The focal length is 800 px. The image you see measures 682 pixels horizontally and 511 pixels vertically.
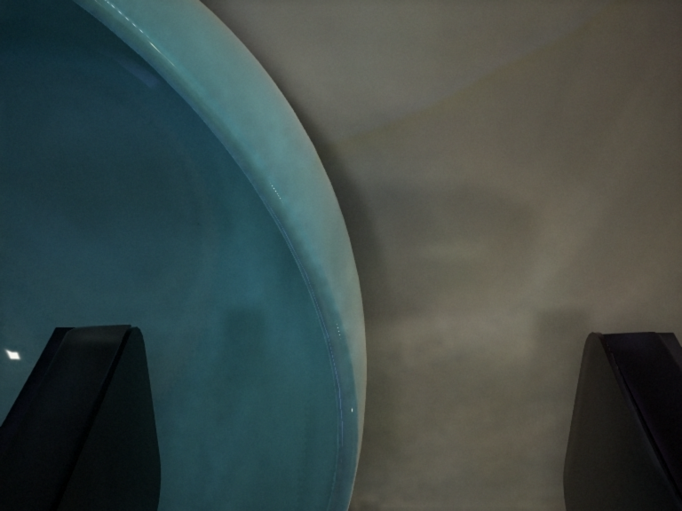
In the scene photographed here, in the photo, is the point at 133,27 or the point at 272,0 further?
the point at 272,0

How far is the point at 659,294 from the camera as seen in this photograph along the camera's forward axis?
115mm

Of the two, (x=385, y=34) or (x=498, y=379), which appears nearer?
(x=385, y=34)

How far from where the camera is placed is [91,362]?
0.066 m

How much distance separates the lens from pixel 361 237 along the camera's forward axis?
0.405 feet

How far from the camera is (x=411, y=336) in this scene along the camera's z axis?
0.130m

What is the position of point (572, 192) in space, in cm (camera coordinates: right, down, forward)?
(3.3, -0.9, 11.4)

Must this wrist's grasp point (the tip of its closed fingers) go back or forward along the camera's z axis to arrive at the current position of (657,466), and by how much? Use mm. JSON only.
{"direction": "back", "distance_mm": 23}

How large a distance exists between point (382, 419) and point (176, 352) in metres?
0.037

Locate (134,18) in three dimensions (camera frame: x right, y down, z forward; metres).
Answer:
(-0.016, -0.018, 0.061)

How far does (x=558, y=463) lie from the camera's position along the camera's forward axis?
125mm

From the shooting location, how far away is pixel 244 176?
0.114 meters

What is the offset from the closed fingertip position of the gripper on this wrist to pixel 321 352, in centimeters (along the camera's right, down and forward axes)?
(-0.4, -0.1, 2.6)

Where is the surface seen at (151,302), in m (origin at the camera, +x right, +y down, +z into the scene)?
(-0.031, 0.008, 0.131)

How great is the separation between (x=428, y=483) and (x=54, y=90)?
87mm

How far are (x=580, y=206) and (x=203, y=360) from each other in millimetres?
63

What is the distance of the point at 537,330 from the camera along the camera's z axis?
0.124 metres

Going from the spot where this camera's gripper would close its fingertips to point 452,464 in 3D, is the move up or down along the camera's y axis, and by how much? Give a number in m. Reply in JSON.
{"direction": "down", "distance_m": 0.021}

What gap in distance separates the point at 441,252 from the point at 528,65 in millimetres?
31

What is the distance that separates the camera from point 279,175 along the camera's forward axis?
0.066 meters

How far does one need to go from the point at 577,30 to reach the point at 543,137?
1.5cm

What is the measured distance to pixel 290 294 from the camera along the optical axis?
114mm

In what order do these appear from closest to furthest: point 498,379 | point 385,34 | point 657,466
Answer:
point 657,466
point 385,34
point 498,379

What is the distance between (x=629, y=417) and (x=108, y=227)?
0.090m

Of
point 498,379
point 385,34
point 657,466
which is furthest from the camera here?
point 498,379

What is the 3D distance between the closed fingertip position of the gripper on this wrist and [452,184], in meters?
0.048

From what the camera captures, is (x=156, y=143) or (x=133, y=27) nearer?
(x=133, y=27)
